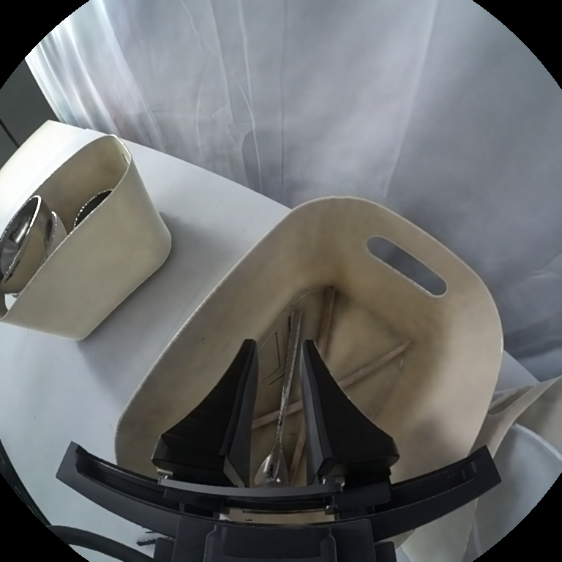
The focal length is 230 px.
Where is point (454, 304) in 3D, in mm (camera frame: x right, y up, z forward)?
(138, -18, 151)

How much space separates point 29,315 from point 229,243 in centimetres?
26.3

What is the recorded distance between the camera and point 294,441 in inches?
8.04

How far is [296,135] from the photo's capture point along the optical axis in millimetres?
284

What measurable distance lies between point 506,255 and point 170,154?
0.73 meters

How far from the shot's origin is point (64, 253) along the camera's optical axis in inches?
5.65

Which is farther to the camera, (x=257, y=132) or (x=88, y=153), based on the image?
(x=257, y=132)

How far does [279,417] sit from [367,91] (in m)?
0.34

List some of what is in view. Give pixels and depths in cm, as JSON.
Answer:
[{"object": "brown wooden chopstick", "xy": [325, 325], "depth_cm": 24.0}]

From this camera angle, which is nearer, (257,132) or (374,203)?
(374,203)

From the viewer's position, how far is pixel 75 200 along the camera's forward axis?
0.786ft

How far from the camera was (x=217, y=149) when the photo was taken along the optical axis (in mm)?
401

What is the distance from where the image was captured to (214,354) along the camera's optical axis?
0.521ft

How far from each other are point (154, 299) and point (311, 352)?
0.24m

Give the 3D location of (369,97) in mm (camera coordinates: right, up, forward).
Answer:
(91, 188, 177)

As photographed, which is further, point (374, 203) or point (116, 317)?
point (116, 317)

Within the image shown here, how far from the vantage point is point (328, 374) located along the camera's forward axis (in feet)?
0.29

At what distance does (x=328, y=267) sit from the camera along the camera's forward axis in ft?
0.74
